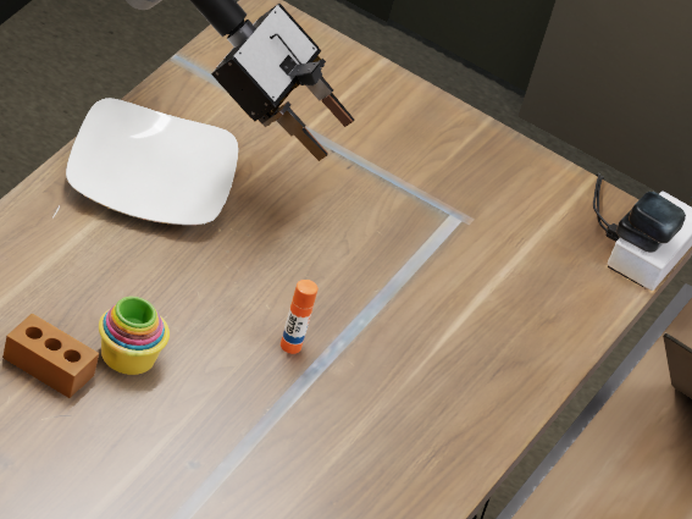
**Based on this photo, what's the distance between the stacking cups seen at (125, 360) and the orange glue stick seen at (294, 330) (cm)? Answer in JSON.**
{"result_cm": 22}

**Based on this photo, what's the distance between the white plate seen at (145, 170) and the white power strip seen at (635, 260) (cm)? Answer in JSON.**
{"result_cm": 65}

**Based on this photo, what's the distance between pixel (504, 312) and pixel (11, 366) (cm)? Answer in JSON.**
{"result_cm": 66}

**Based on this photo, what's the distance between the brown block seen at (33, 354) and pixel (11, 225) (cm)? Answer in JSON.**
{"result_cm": 27}

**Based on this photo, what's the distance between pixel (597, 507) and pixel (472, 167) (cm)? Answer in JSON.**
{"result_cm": 57}

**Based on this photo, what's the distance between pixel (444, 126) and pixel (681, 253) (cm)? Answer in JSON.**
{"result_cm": 38}

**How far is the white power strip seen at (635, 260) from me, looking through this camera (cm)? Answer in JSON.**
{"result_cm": 397}

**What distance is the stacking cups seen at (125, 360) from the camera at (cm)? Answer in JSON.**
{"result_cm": 364}

